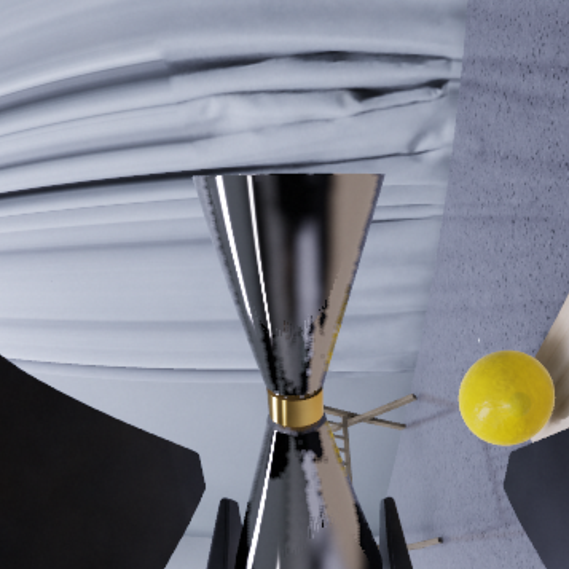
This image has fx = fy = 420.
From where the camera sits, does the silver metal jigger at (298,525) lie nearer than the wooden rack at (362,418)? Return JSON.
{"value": true}

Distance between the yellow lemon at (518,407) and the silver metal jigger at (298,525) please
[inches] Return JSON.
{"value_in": 6.8}

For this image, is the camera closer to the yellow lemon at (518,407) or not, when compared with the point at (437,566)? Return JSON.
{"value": true}

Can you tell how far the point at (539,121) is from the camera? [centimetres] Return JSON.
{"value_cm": 25.7}

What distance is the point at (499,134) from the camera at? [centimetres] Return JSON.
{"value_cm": 33.5}

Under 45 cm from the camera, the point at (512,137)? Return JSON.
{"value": true}

